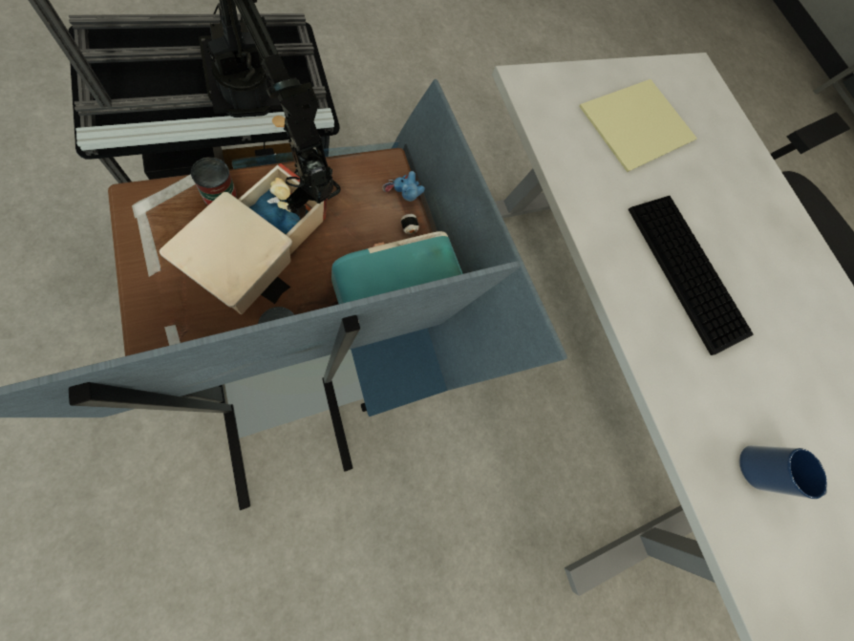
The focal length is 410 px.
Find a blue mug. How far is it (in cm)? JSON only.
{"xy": [776, 468], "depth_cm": 72.5}
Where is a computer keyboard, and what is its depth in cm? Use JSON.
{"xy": [654, 221], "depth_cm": 93.5}
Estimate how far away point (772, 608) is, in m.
0.711
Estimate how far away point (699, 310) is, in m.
0.875
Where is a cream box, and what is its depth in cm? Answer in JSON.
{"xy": [236, 248], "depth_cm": 67.4}
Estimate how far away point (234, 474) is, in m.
1.190
